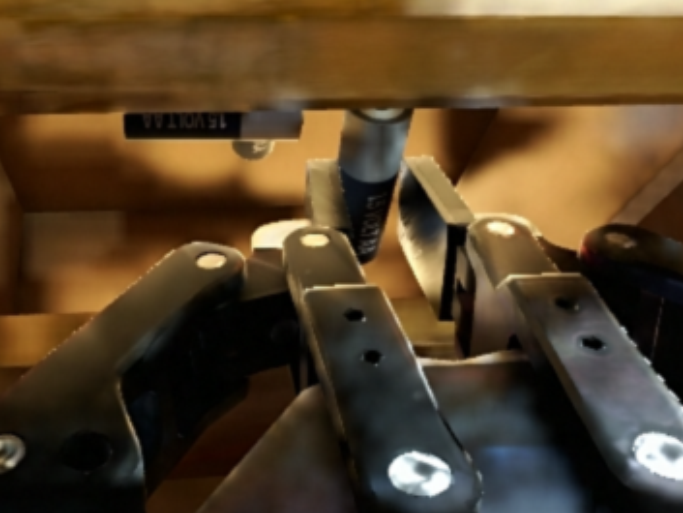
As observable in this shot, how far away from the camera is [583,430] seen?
0.082 meters

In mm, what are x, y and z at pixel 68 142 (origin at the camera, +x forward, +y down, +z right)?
(234, -39, -93)

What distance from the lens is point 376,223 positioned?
17.1 cm

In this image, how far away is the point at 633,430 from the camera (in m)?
0.080

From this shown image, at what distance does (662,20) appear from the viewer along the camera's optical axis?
0.113 m

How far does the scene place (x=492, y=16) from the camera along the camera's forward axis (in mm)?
107

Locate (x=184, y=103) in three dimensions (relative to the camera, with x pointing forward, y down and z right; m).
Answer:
(0.117, -0.026, -0.026)

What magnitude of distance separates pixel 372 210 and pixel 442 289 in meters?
0.031

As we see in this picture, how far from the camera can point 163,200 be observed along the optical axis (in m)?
0.275

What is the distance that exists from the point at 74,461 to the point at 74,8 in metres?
0.061

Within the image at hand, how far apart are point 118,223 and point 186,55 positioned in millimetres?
182

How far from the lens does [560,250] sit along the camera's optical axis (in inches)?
5.29

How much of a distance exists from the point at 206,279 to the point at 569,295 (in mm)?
53

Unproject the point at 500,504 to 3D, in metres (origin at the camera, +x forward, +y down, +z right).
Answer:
(0.078, 0.025, 0.016)

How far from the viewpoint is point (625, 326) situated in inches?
5.25

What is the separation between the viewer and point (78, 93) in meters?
0.111
